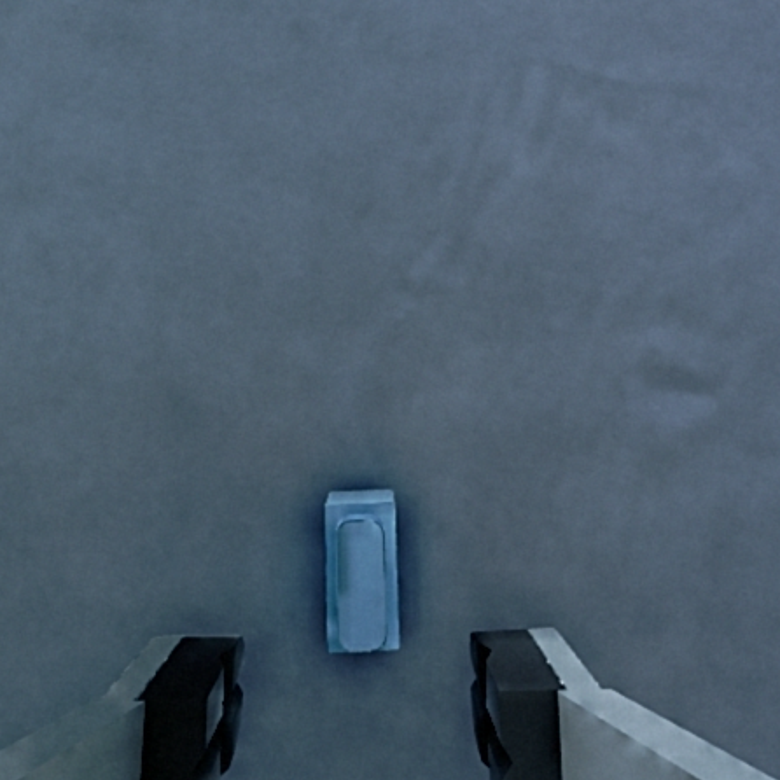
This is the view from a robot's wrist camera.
<question>Could you tell me how far to the left or right the spot at (x=299, y=336) is from the fingers? [centimeters] Count right as positive.</question>
<answer>-1.6</answer>
<question>How far is the spot at (x=299, y=336) beyond where the jaws currently end, along the gripper axis? [centimeters]</question>
<answer>2.8</answer>
